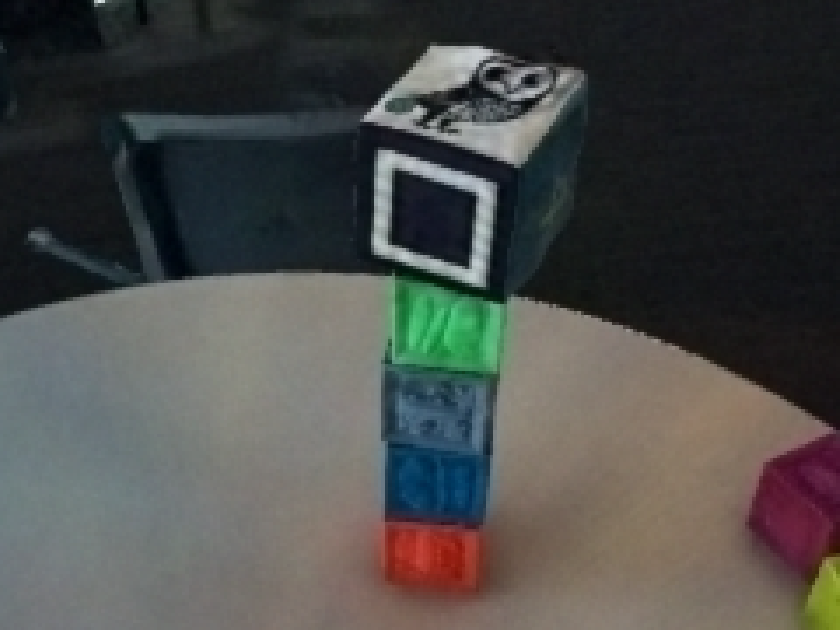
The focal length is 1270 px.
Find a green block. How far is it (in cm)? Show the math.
Pixel: (460, 344)
Endpoints: (392, 318), (503, 330)
Size in the image = sqrt((503 - 392)**2 + (330 - 318)**2) = 112 px
Real size ~ 5.3 cm
Distance = focal length * real size / size in the image = 1270 * 5.3 / 112 = 60.1 cm
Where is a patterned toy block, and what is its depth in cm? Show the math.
Pixel: (446, 180)
Endpoints: (437, 286), (492, 49)
Size in the image = sqrt((492 - 437)**2 + (286 - 49)**2) = 243 px
Real size ~ 10.9 cm
Distance = focal length * real size / size in the image = 1270 * 10.9 / 243 = 57.0 cm
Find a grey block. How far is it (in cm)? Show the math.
Pixel: (460, 418)
Endpoints: (381, 389), (493, 417)
Size in the image = sqrt((493 - 381)**2 + (417 - 389)**2) = 115 px
Real size ~ 5.7 cm
Distance = focal length * real size / size in the image = 1270 * 5.7 / 115 = 62.9 cm
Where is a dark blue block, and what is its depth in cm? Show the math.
Pixel: (421, 495)
Endpoints: (385, 472), (490, 472)
Size in the image = 490 - 385 = 105 px
Real size ~ 5.5 cm
Distance = focal length * real size / size in the image = 1270 * 5.5 / 105 = 66.5 cm
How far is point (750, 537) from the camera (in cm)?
74.9
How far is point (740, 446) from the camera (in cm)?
80.2
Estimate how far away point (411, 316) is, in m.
0.61
